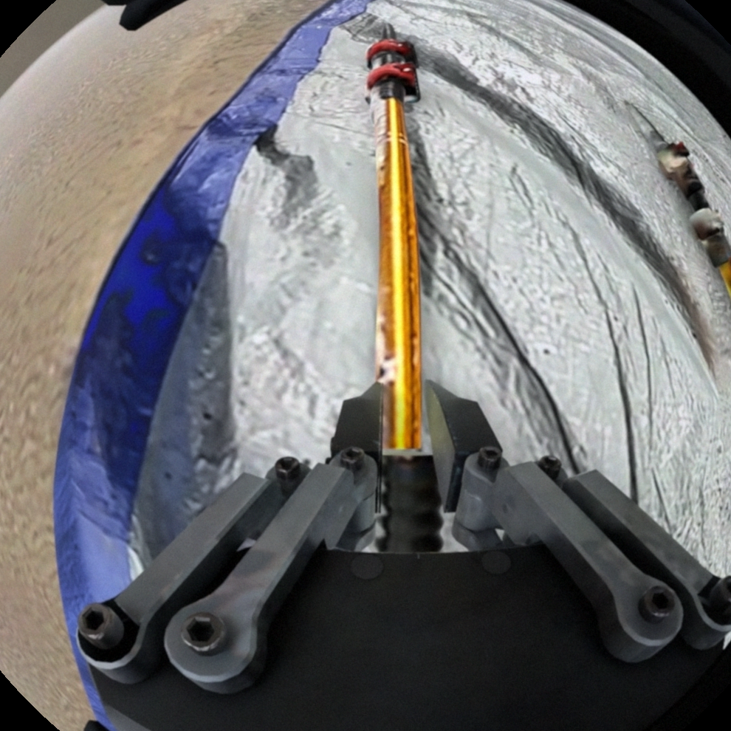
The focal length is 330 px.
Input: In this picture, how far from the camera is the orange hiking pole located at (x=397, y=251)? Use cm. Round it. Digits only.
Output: 13
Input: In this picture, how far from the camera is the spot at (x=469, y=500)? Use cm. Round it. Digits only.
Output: 7
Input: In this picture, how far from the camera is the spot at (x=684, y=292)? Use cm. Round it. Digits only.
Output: 14
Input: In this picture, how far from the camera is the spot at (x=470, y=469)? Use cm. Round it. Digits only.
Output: 6
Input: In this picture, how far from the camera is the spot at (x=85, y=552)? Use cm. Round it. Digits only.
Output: 13
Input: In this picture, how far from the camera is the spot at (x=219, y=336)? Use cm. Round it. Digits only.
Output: 15
